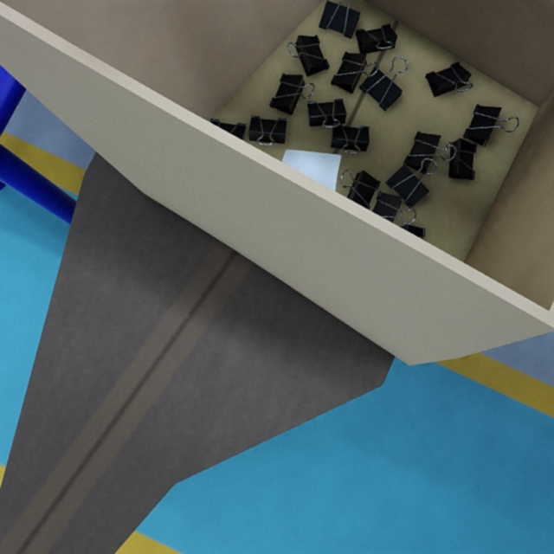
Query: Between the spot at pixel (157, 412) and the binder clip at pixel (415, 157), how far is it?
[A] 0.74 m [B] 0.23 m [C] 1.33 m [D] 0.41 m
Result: D
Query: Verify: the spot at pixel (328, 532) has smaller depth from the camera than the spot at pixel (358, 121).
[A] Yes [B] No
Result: B
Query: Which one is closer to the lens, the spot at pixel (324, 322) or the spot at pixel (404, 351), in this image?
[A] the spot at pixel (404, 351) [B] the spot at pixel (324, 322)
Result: A
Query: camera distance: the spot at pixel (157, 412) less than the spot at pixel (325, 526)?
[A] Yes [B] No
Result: A
